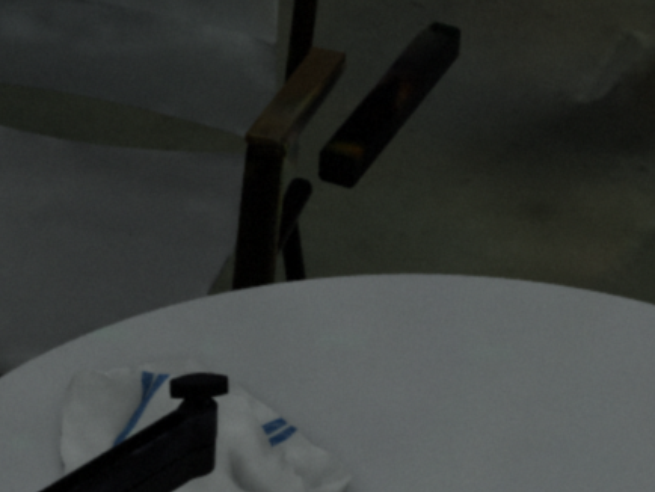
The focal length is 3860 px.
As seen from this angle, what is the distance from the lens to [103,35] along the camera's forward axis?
367.8cm

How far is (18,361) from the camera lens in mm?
3398

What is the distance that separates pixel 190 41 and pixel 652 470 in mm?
963

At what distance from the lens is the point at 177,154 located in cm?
368.0

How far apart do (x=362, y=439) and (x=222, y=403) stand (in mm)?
126

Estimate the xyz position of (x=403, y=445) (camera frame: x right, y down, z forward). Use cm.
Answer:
(5.6, 14.7, 284.6)

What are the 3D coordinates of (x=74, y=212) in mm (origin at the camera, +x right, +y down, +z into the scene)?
(-236, -32, 3616)

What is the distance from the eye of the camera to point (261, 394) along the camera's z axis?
2890mm

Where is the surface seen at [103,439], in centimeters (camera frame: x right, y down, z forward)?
(-16.3, 14.1, 281.4)

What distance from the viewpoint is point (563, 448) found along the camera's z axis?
2.851 metres

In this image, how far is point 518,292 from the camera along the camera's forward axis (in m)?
3.011

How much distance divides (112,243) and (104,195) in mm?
82

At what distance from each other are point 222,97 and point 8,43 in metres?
0.217

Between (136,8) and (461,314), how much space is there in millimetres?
779

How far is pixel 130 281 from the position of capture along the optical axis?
351.1cm

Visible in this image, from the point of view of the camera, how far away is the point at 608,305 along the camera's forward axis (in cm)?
300.1

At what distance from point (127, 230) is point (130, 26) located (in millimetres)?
207

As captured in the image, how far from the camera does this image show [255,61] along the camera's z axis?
3.632 metres
